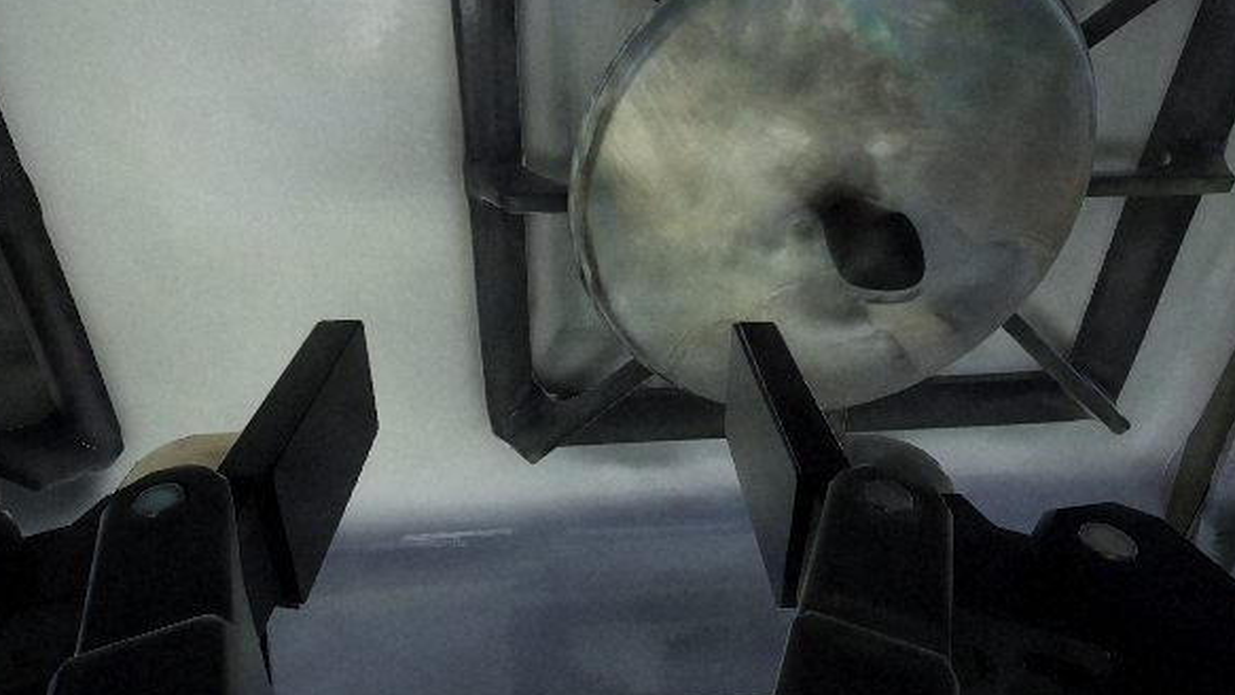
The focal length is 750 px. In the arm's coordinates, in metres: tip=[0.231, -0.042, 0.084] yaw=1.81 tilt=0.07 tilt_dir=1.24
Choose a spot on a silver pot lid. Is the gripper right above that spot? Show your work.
Silver pot lid: at (814, 100)
Going straight down, the gripper lands at: (540, 112)
Gap right in the picture ~ 0.072 m
Gap up in the picture ~ 0.021 m
Picture right, in the arm's axes = (cos(yaw), sin(yaw)) = (cos(1.81), sin(1.81)) = (-0.237, 0.972)
Picture up, in the arm's axes = (-sin(yaw), cos(yaw)) = (-0.972, -0.237)
Move = gap right * picture right + gap up * picture up = 0.072 * (-0.237, 0.972) + 0.021 * (-0.972, -0.237) = (-0.037, 0.065) m
Goal = tip + move = (0.231, -0.042) + (-0.037, 0.065) = (0.194, 0.023) m
Distance to move = sqrt((-0.037)**2 + 0.065**2) = 0.075 m
Lined up (within 0.02 m)? 0.075 >= 0.02, so no
